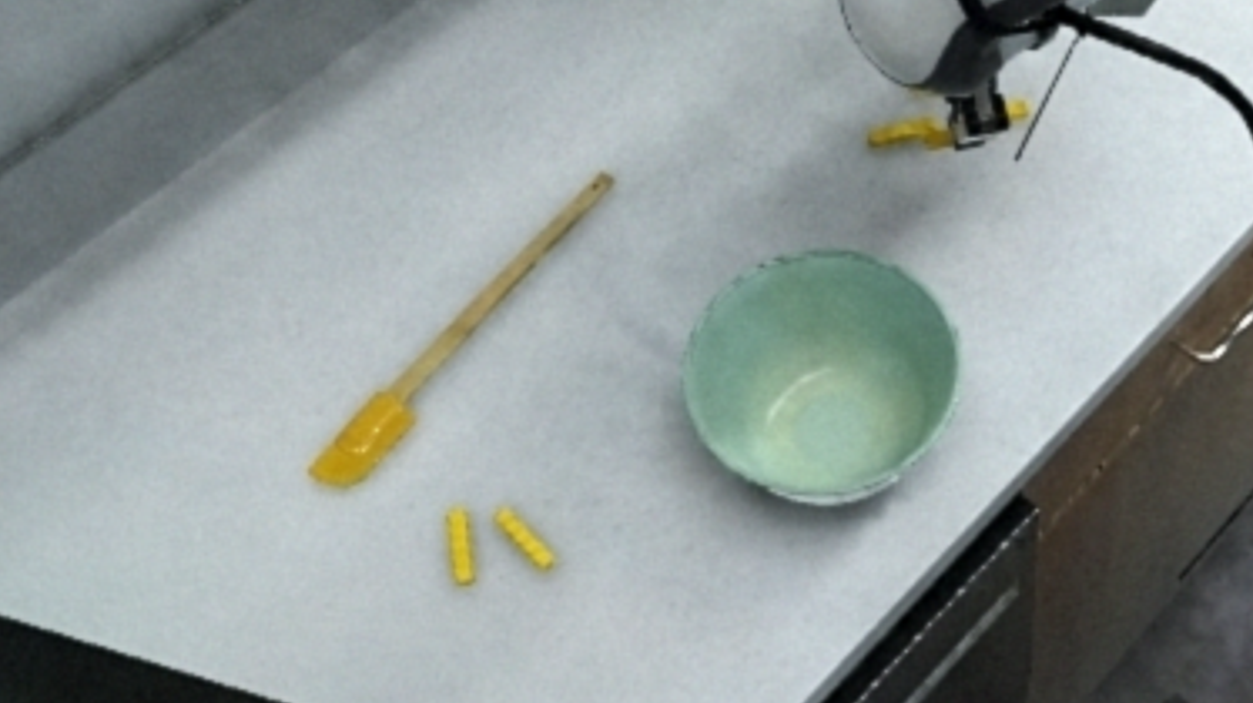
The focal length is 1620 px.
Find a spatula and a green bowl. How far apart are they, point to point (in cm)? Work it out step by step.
Spatula: at (376, 430), depth ≈ 105.5 cm
Green bowl: at (799, 339), depth ≈ 104.5 cm
Offset in the image plane ≈ 28.1 cm
Depth offset = 105.5 − 104.5 = 1.0 cm
Total distance = √(offset in the image plane² + depth offset²) = √(28.1² + 1.0²) = 28.1 cm
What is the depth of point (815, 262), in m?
1.013
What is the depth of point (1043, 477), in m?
1.116
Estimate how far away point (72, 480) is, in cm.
106.3
